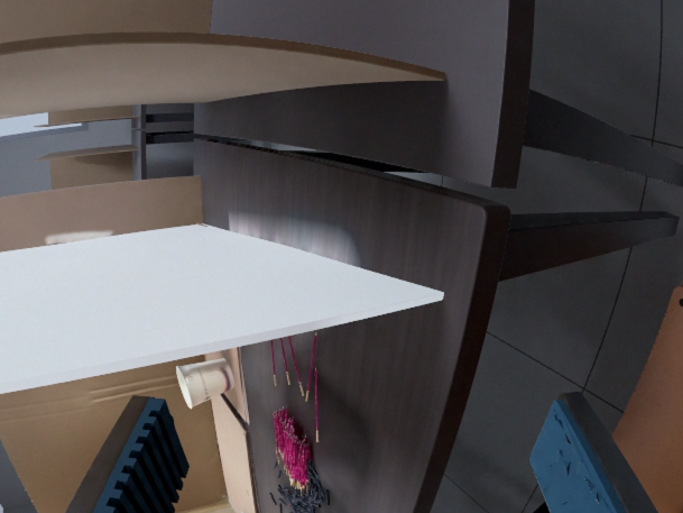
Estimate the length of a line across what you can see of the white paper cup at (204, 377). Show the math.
True span ≈ 6.1 cm
Endpoints: (200, 362), (211, 397)
Span in the image = √((211 − 200)² + (397 − 362)²) = 37 px
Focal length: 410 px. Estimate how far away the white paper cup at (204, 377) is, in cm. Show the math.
Depth = focal length × true span ÷ span in the image = 410 × 6.1 ÷ 37 = 67.6 cm
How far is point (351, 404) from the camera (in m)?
0.348
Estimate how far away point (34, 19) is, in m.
0.394
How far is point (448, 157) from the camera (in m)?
0.214
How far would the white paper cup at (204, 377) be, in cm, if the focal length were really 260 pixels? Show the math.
Depth = focal length × true span ÷ span in the image = 260 × 6.1 ÷ 37 = 42.9 cm
